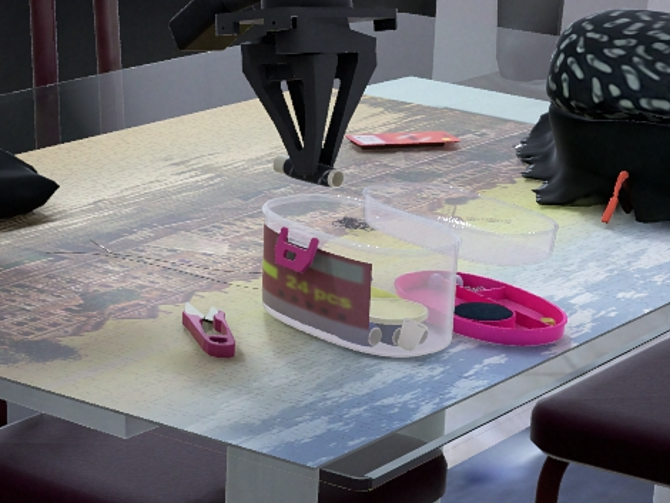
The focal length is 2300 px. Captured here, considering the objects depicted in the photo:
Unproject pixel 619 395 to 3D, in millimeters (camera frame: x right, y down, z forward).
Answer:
(286, 145, 2317)

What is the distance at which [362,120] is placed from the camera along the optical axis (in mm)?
2051

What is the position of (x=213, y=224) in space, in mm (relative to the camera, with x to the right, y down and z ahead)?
(-89, -20, 1676)

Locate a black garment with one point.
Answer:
[588,170]

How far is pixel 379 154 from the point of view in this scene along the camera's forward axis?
1.922 metres

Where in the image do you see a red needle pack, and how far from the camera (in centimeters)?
(384, 138), 194.9 centimeters

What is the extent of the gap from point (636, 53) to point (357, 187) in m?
0.241

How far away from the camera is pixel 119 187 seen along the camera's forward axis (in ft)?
5.811

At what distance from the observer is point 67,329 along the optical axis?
141.5 centimetres

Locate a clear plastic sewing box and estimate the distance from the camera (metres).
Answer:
(388, 238), 1.467 metres

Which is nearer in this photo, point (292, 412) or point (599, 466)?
point (292, 412)

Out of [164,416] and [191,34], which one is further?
[191,34]

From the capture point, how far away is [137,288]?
4.948 feet

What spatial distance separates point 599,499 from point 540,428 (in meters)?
1.034

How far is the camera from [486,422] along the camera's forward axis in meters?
1.292

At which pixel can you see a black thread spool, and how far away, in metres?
[330, 175], 1.421 metres

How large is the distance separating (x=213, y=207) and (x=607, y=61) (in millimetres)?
321

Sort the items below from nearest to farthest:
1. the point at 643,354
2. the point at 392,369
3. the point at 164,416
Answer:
the point at 164,416
the point at 392,369
the point at 643,354

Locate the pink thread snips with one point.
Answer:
[214, 346]

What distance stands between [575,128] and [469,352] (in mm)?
411

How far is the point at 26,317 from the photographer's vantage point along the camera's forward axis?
143.6cm

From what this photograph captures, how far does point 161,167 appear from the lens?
184.1 centimetres
